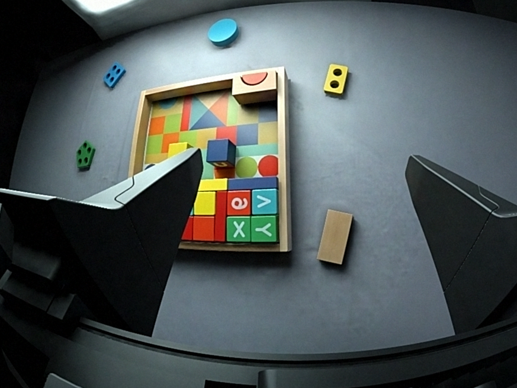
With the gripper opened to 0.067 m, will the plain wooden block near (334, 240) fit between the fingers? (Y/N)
Y.
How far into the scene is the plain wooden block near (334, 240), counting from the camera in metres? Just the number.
0.305
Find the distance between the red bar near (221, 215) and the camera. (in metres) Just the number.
0.309
